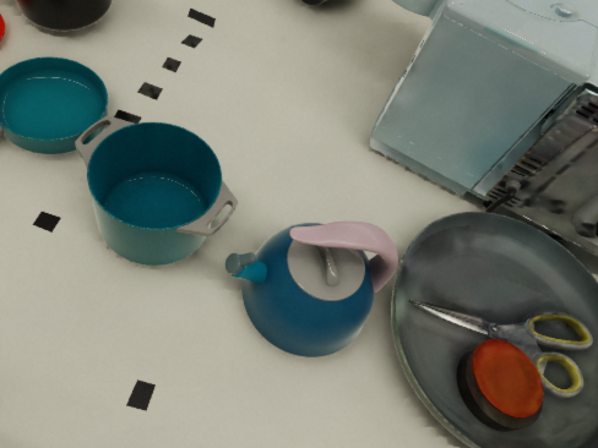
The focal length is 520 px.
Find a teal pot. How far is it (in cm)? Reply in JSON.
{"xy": [173, 205], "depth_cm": 52.5}
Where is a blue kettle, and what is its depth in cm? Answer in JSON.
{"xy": [308, 332], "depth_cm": 44.3}
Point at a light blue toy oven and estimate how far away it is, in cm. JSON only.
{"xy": [534, 65], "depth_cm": 45.0}
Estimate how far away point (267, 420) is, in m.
0.442
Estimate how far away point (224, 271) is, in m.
0.503
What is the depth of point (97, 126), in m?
0.463
